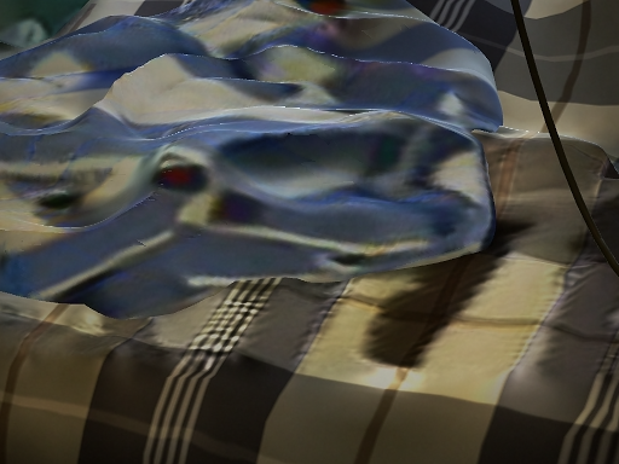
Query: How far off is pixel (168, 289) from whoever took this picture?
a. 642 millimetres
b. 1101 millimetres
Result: b
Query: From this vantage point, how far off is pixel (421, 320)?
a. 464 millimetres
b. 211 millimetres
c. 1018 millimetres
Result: c
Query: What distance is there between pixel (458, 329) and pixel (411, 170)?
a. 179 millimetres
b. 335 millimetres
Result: a
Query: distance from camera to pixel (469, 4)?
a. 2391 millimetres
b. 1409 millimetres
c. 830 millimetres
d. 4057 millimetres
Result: b
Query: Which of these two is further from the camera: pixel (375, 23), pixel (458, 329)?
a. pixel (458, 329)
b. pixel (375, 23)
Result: b
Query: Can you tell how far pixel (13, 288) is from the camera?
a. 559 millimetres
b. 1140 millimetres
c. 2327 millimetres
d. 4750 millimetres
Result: b
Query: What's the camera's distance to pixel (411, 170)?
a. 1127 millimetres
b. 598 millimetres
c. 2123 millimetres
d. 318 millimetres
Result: a
